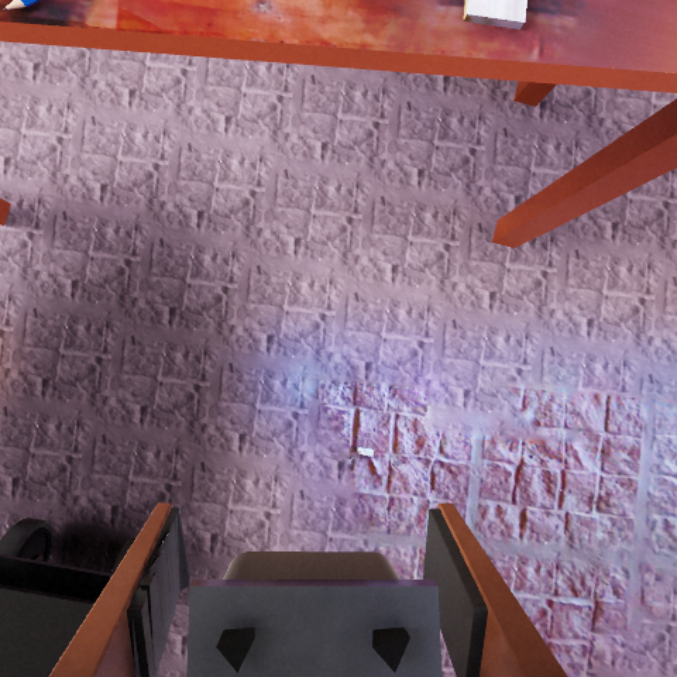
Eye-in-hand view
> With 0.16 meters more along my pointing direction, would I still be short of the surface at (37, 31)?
Yes.
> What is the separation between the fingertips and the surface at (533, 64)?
That's about 0.363 meters.
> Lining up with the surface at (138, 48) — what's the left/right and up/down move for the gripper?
0.124 meters left and 0.219 meters up, roughly.
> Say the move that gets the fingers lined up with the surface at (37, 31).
Needs 0.195 meters left and 0.227 meters up to point at the surface at (37, 31).
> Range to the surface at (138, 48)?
0.340 meters, roughly.
